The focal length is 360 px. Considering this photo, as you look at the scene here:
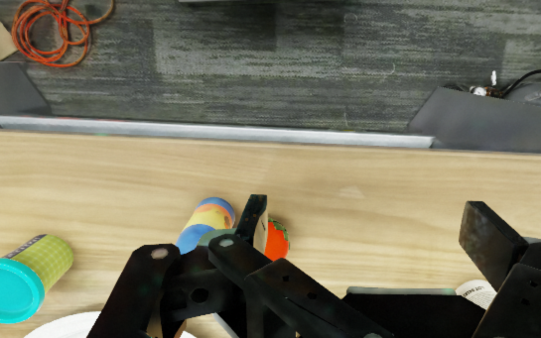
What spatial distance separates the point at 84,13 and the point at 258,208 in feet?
4.61

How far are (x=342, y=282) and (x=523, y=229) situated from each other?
0.17 m

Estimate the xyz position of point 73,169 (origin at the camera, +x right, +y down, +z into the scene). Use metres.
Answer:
(-0.155, 0.001, 0.308)

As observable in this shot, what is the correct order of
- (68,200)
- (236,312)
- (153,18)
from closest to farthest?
(236,312)
(68,200)
(153,18)

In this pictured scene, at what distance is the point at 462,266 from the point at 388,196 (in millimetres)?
102

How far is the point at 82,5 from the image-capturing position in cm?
128.2

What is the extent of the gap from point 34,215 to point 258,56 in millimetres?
1079

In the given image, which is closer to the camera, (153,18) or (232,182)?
(232,182)

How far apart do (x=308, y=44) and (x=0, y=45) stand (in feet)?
3.39

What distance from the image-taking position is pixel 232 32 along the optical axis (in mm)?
1277

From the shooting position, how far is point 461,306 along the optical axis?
0.289ft

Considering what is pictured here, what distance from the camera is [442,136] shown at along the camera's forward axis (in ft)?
3.48

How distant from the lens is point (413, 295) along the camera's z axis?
9.3 cm

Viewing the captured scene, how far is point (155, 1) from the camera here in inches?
49.75

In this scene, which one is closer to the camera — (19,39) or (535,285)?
(535,285)

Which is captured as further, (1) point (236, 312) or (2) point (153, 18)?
(2) point (153, 18)

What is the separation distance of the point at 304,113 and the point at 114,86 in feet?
2.24

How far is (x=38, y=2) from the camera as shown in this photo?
1288mm

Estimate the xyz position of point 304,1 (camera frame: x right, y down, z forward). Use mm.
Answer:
(117, -566, 1212)

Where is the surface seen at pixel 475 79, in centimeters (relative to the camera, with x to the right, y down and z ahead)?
(76.9, -33.4, 127.3)

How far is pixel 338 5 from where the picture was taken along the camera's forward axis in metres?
1.23

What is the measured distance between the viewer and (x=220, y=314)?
0.12m

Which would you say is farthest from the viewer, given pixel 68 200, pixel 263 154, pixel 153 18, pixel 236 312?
pixel 153 18
